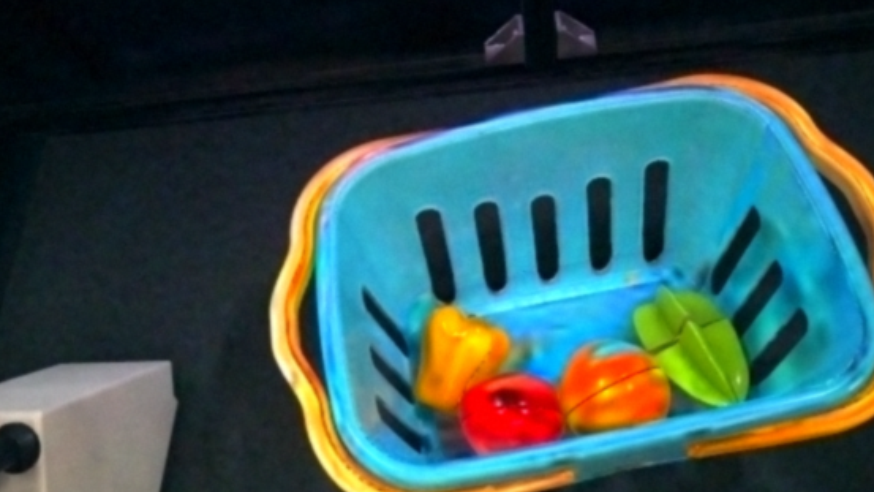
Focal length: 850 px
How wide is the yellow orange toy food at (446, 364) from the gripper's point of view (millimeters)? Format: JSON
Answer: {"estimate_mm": 35}
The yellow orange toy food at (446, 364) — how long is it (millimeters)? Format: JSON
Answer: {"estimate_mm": 50}
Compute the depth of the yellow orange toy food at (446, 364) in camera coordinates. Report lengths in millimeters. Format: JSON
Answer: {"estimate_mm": 468}
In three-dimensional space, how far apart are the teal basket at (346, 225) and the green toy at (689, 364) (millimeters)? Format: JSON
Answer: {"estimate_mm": 198}
